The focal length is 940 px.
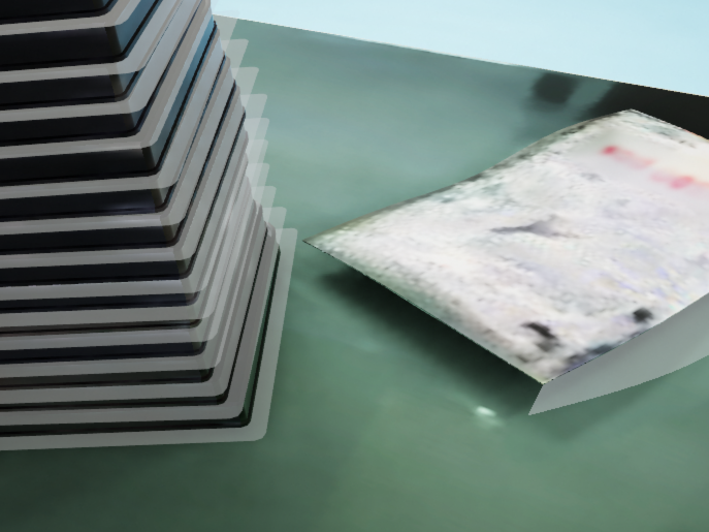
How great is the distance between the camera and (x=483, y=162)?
355 mm

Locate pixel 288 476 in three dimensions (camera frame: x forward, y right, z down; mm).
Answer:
(240, -17, 54)

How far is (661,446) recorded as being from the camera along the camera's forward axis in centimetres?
23.6

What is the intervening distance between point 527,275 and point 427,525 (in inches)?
3.31

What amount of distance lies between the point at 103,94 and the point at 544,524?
0.139 meters

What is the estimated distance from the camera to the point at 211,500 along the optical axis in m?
0.237

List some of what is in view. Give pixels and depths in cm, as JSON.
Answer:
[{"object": "white plastic bag", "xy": [574, 253], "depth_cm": 28.2}]

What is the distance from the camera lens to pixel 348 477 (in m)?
0.238

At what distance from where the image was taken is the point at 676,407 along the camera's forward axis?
24.6cm

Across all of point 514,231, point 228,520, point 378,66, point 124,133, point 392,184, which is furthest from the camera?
point 378,66

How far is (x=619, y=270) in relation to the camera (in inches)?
10.80

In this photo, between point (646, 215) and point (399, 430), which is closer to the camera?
point (399, 430)

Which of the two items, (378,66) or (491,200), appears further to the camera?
(378,66)

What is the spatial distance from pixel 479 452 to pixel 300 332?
7.2cm

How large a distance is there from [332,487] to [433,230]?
96 mm

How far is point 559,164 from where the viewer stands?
32.0cm

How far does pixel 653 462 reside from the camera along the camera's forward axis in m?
0.232

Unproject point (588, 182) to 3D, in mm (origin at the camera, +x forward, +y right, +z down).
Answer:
(310, 77, -27)
